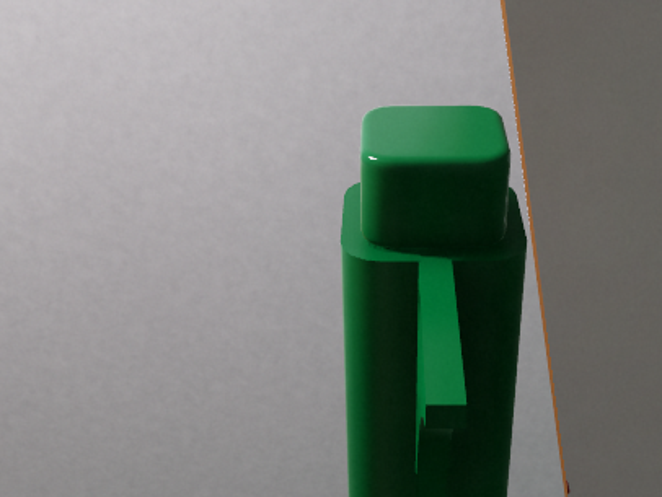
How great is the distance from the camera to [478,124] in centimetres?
13.2

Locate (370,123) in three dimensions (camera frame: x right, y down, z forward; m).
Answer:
(0.005, -0.016, 0.133)

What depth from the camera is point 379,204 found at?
12.6 centimetres

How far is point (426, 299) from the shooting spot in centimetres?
11.9

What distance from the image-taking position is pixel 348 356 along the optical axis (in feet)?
0.448

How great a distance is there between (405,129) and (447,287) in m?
0.022

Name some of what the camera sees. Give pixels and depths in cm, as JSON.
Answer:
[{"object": "green elongated block", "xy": [406, 401], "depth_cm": 13.6}]

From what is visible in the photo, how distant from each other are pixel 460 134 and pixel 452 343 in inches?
1.19

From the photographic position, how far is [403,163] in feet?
0.404

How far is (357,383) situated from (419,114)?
0.117 ft

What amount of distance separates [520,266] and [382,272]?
0.017 m

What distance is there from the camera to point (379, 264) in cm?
12.7

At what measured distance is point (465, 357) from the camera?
0.435 feet

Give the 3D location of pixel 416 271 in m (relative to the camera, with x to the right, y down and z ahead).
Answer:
(0.010, 0.003, 0.127)

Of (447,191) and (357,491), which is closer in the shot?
(447,191)

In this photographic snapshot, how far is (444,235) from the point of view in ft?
0.418

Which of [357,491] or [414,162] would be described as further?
[357,491]
